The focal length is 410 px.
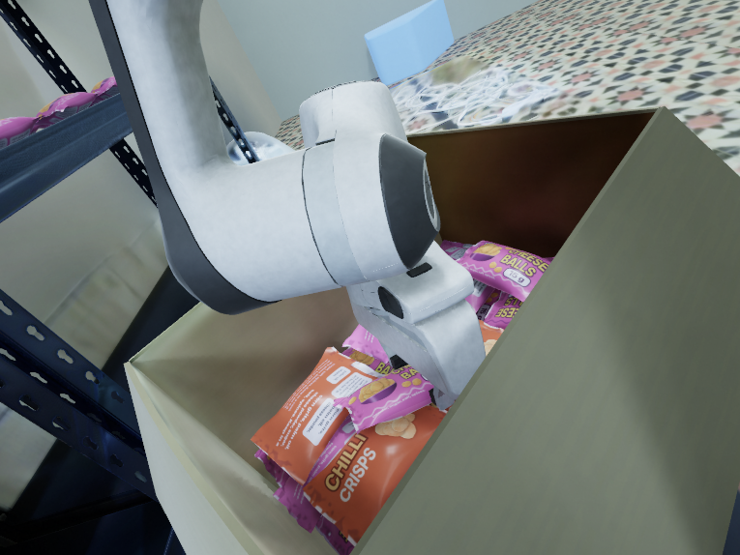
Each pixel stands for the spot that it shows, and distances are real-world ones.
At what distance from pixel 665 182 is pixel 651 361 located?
0.149 meters

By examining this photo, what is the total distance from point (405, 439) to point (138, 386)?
239 millimetres

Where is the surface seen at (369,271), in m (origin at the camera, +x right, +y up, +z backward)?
(-0.001, 0.004, -0.250)

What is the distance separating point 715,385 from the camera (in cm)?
25.4

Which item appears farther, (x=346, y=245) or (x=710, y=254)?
(x=710, y=254)

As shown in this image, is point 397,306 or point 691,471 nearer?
point 691,471

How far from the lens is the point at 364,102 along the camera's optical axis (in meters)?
0.285

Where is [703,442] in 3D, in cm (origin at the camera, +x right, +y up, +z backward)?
(19.4, -9.6, -23.6)

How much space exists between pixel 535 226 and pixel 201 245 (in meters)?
0.419

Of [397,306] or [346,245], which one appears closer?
[346,245]

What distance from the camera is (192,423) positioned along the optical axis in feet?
1.304

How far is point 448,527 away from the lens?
18.6cm

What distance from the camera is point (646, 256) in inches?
10.96

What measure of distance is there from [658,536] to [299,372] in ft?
1.285

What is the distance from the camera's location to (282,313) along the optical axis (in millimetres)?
486

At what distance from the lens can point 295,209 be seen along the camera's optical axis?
0.233 meters

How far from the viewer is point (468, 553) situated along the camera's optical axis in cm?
18.3
